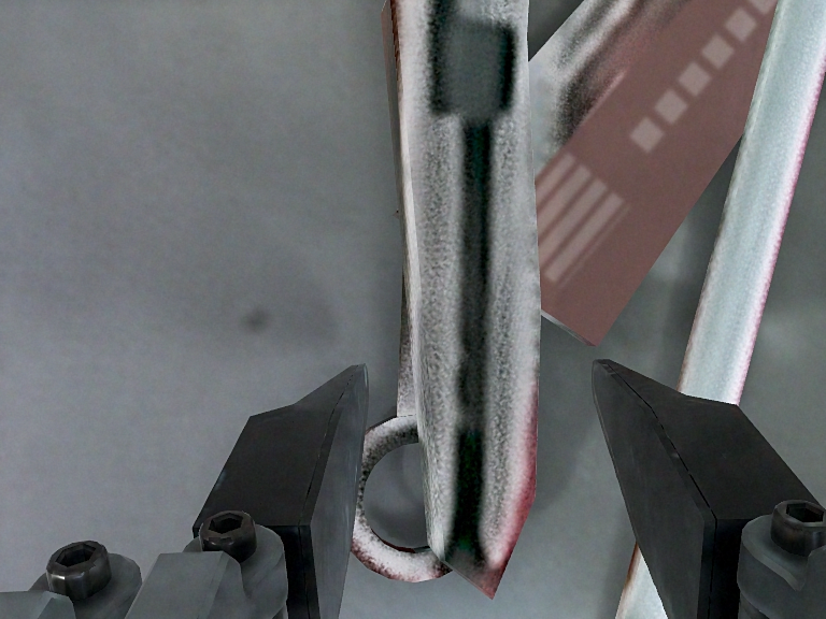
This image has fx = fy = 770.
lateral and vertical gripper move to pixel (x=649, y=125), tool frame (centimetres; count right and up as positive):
3.6, 4.1
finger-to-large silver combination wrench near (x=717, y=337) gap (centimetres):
5.6
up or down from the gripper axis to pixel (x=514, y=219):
up
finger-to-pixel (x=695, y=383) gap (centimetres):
5.1
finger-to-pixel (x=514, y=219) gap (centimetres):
2.9
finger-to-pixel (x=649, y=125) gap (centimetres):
6.7
